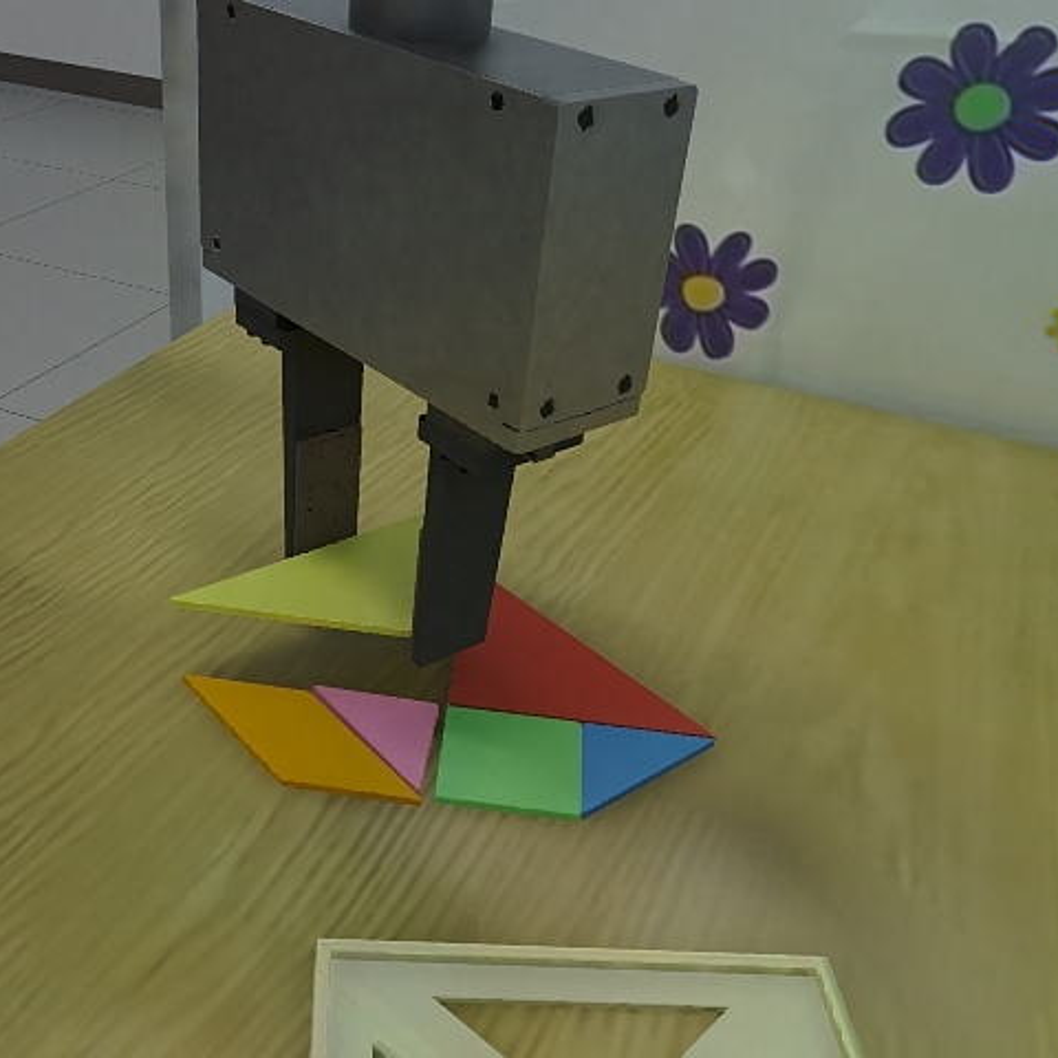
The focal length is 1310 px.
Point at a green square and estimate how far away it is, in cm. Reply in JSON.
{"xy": [547, 768], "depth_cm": 38.9}
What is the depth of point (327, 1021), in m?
0.305
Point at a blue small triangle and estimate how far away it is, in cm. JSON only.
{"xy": [609, 772], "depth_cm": 38.8}
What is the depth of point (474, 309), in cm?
31.0
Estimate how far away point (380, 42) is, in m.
0.313
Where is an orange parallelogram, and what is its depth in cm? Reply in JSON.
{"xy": [300, 732], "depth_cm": 39.7}
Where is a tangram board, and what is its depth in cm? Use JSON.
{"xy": [759, 1021], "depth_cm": 31.5}
